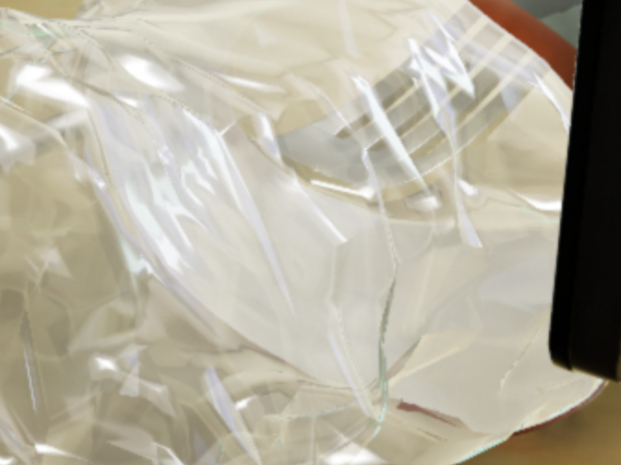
pixel [603, 323] to pixel [588, 253] straight line (meters): 0.007
distance camera to pixel [594, 314] (meters): 0.223
sensor-to-pixel [603, 323] distance (meters): 0.223
pixel [570, 196] distance from lens (meters): 0.220
sensor-to-pixel [588, 253] distance (meters): 0.222
pixel [605, 59] range from camera (meters): 0.216
pixel [612, 344] depth (from camera) (meters): 0.223
